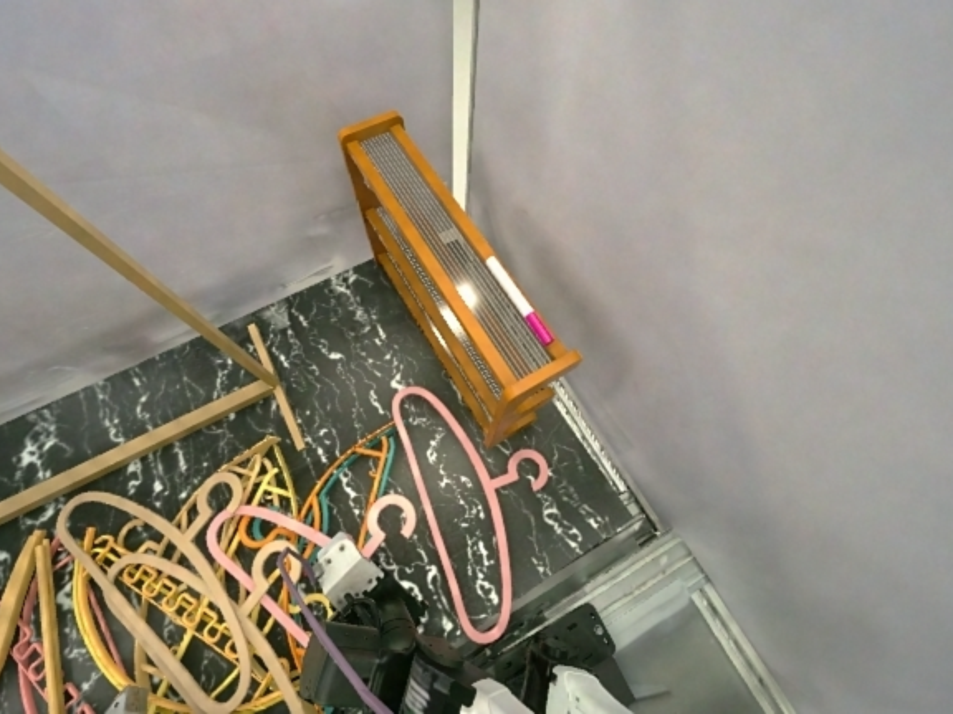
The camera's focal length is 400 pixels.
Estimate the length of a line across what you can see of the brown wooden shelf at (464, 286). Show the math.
True span ≈ 48.9 cm
Edges: (365, 120), (537, 408)
Span in pixels = √((537 − 365)² + (408 − 120)²) = 335 px
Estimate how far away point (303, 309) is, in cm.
83.0
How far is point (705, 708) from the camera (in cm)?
59.0
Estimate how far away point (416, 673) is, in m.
0.340
